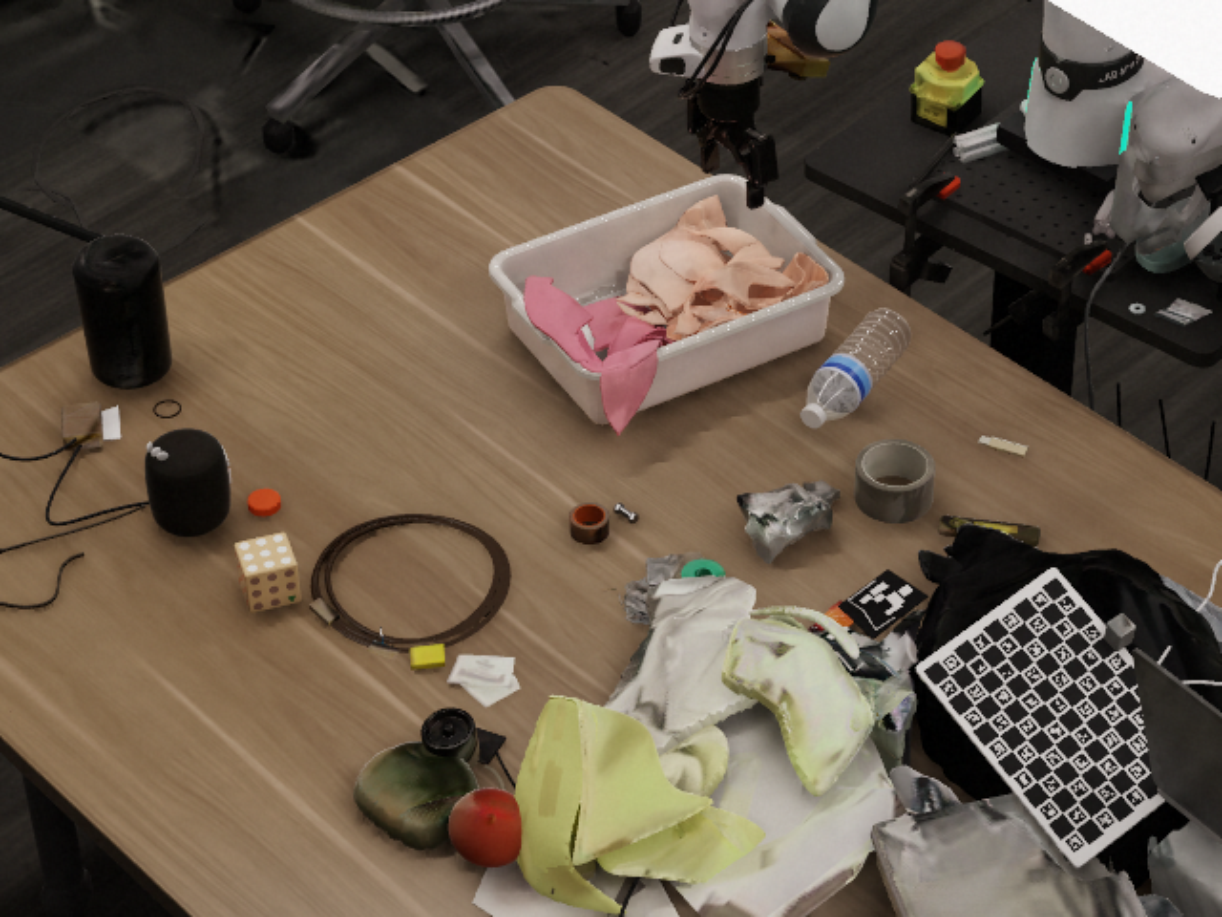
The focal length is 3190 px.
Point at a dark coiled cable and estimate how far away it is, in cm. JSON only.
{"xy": [493, 547], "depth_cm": 353.1}
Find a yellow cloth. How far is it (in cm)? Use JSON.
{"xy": [678, 824], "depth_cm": 316.4}
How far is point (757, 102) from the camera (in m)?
3.633
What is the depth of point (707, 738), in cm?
323.8
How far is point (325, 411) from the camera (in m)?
3.719
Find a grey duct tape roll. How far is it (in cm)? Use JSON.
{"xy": [902, 503], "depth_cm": 353.0}
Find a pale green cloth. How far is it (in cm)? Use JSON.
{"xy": [821, 719], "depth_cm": 317.8}
